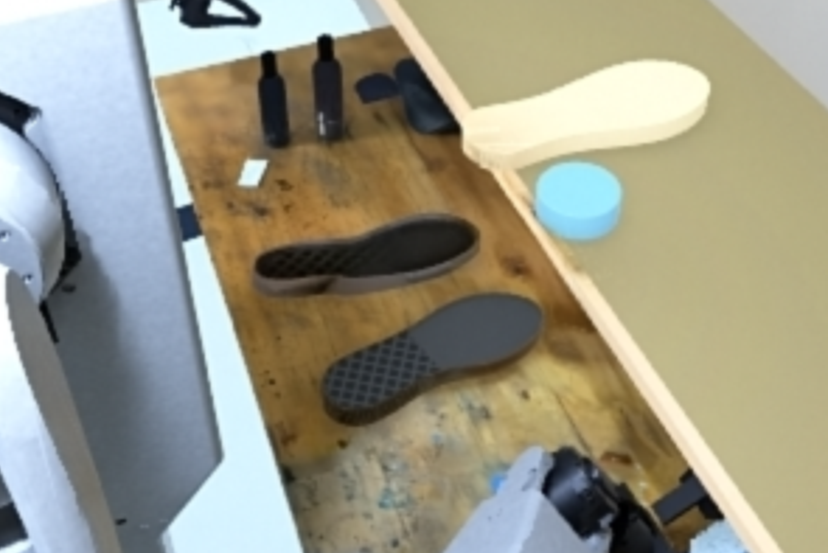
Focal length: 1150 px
**Question:** Estimate the camera's range to the cream sole near (652, 108). I need it in feet. Roughly is fine. Tell me briefly.
**Answer:** Looks like 4 ft.

